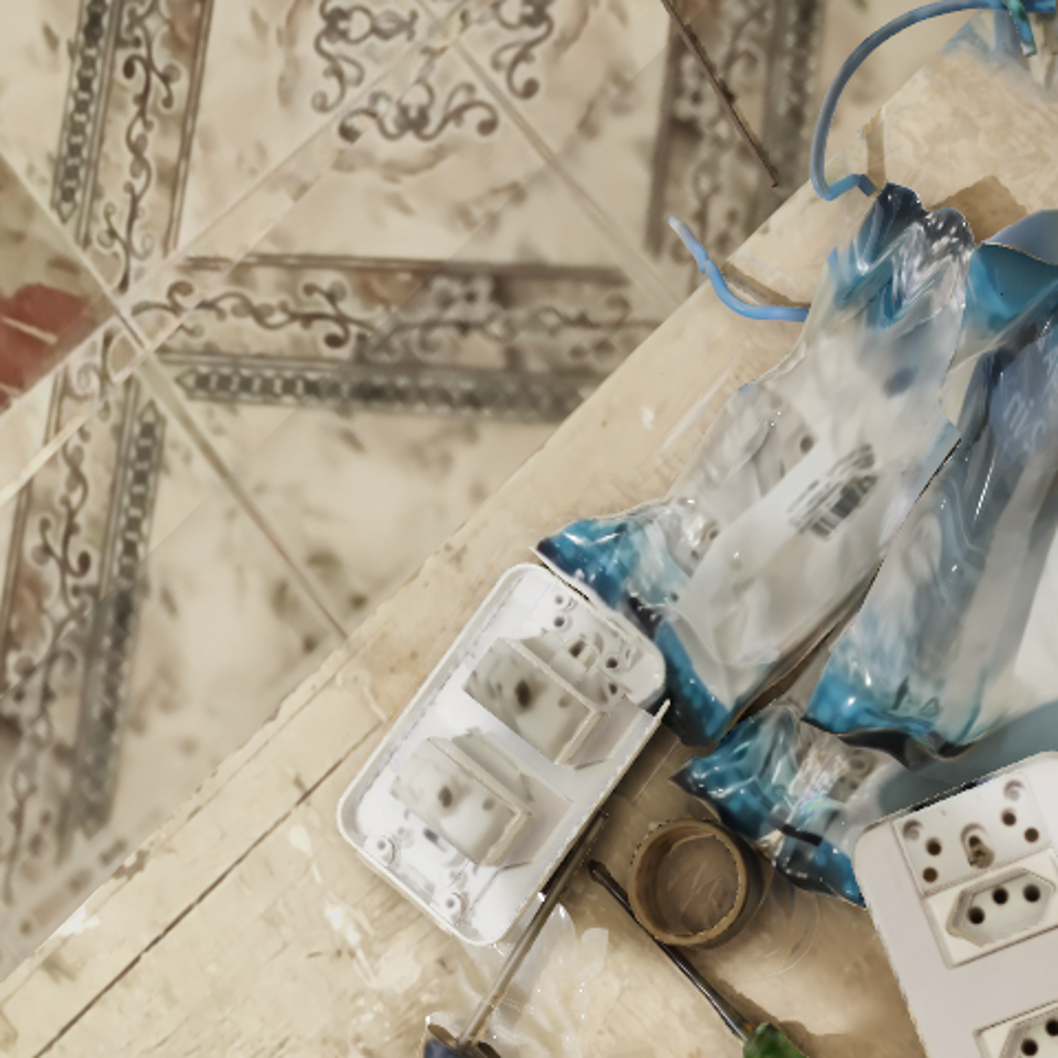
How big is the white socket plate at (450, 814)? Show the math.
Physical size ≈ 12.1 cm
Edge pixels: (403, 895), (605, 617)
Apparent size = √((605 − 403)² + (895 − 617)²) = 344 px
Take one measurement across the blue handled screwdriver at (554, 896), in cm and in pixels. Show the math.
Physical size ≈ 7.5 cm
Edge pixels: (492, 998), (605, 813)
Apparent size = √((605 − 492)² + (998 − 813)²) = 217 px
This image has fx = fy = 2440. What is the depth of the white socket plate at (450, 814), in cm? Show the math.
Distance from the camera = focal length × physical size ÷ apparent size = 2440 × 12.1 ÷ 344 = 85.8 cm
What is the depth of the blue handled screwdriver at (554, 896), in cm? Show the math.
Distance from the camera = focal length × physical size ÷ apparent size = 2440 × 7.5 ÷ 217 = 84.3 cm
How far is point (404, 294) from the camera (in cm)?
174.3
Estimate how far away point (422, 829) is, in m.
0.87
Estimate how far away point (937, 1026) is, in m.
0.77
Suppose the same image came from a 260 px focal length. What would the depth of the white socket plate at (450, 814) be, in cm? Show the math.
Distance from the camera = focal length × physical size ÷ apparent size = 260 × 12.1 ÷ 344 = 9.1 cm
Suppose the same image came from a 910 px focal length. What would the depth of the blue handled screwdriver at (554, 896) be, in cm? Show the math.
Distance from the camera = focal length × physical size ÷ apparent size = 910 × 7.5 ÷ 217 = 31.5 cm
